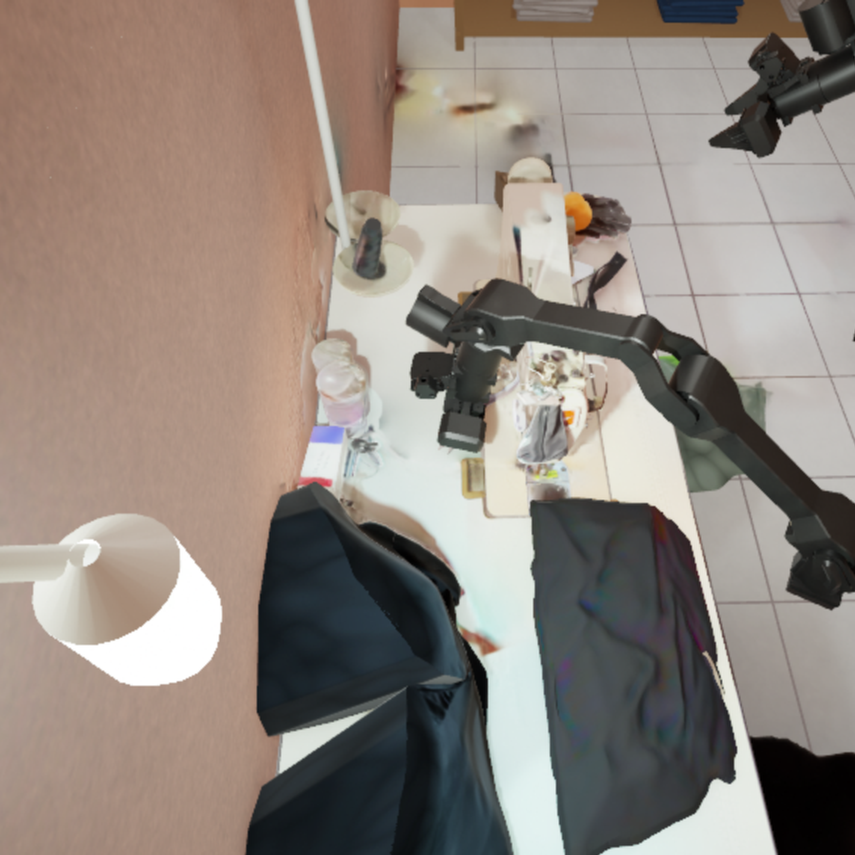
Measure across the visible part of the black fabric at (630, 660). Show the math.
Actual size ≈ 40.3 cm
Endpoints: (609, 501), (654, 835)
Apparent size = √((654 − 609)² + (835 − 501)²) = 337 px
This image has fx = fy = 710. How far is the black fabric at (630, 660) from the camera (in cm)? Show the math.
Distance = focal length × actual size ÷ apparent size = 710 × 40.3 ÷ 337 = 84.9 cm
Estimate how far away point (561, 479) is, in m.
1.025
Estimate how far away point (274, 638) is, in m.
0.775
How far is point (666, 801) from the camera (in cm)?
78.0
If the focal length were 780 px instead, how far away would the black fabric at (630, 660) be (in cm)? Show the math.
Distance = focal length × actual size ÷ apparent size = 780 × 40.3 ÷ 337 = 93.3 cm
